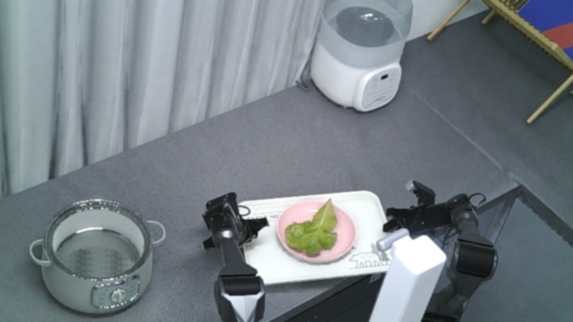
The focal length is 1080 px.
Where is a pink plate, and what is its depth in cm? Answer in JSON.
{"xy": [345, 235], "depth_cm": 270.1}
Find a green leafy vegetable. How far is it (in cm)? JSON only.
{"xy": [307, 238], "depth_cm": 266.8}
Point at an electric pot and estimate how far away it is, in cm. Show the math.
Position in the image: (97, 261)
Edges: (68, 307), (120, 203)
Span in the image = sqrt((120 - 68)**2 + (307 - 203)**2) = 116 px
Physical span ~ 27.3 cm
Depth = focal length * physical span / span in the image = 1080 * 27.3 / 116 = 254.2 cm
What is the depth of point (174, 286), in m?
2.569
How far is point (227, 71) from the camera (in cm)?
292.8
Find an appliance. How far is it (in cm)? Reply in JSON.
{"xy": [359, 58], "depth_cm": 297.4}
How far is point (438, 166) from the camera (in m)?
3.022
